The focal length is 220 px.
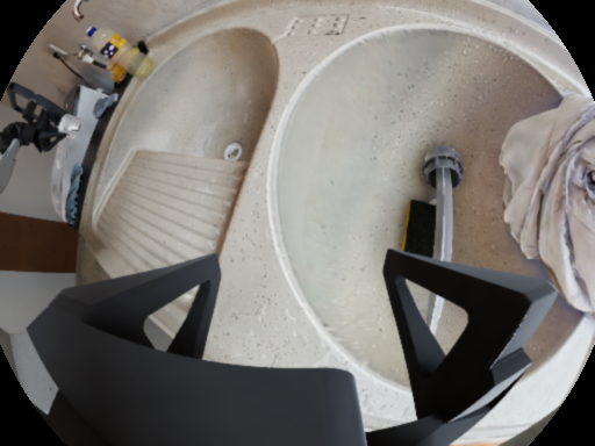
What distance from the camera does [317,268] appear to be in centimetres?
26.2

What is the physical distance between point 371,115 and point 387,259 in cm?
31.5

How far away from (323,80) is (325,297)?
0.891 ft

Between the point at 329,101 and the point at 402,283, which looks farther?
the point at 329,101

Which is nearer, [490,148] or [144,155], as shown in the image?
[490,148]

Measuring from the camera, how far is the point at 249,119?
1.643 feet

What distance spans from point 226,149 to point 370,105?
0.38 meters

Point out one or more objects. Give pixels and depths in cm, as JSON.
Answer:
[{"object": "black ledge", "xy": [90, 152], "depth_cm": 43.0}, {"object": "clear bottle", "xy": [128, 56], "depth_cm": 30.5}, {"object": "long light-grey rod", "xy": [444, 179], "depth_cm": 31.8}]

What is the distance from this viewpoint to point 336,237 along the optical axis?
0.32m

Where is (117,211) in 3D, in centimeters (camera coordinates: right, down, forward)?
(-40.0, -2.5, 37.9)

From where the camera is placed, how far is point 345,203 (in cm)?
35.0

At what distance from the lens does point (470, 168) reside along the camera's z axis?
336mm

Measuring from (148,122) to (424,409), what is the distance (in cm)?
70.1

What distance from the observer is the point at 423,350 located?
67mm

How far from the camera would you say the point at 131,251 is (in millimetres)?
320

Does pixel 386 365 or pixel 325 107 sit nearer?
pixel 386 365

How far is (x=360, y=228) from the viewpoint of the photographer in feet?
1.18

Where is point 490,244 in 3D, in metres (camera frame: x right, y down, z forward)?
(0.364, 0.040, 0.303)
